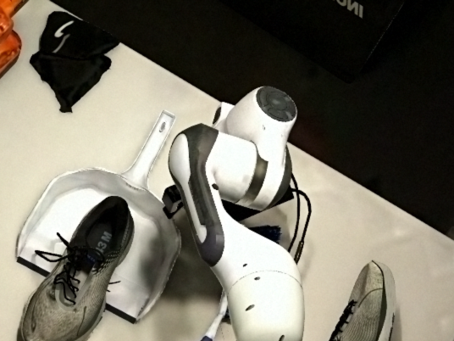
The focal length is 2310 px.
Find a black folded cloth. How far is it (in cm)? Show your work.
Position in the image: (59, 33)
Edges: (44, 29), (119, 43)
Size in the image = √((119 − 44)² + (43 − 29)²) = 76 px
True size ≈ 12.9 cm
Depth = focal length × true size / size in the image = 2310 × 12.9 / 76 = 392.1 cm
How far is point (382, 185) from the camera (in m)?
4.839
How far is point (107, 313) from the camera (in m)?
3.771
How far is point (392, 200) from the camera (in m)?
4.833
